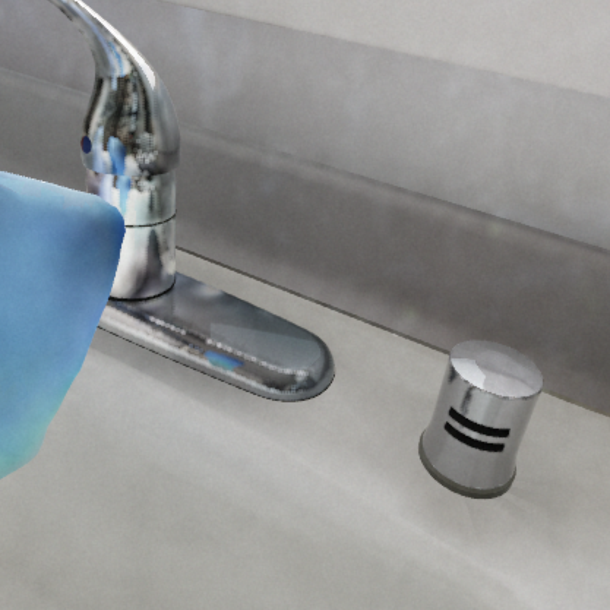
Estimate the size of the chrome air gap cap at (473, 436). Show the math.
Real span ≈ 6.6 cm
Endpoints: (455, 492), (504, 345)
Span in pixels = √((504 − 455)² + (492 − 345)²) = 155 px
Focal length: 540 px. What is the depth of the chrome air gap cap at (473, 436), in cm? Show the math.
Distance from the camera = focal length × real span ÷ span in pixels = 540 × 6.6 ÷ 155 = 23.0 cm
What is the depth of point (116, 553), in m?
0.277
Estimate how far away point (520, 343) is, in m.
0.343
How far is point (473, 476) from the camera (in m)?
0.227
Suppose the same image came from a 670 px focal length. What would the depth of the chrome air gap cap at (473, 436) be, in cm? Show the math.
Distance from the camera = focal length × real span ÷ span in pixels = 670 × 6.6 ÷ 155 = 28.5 cm
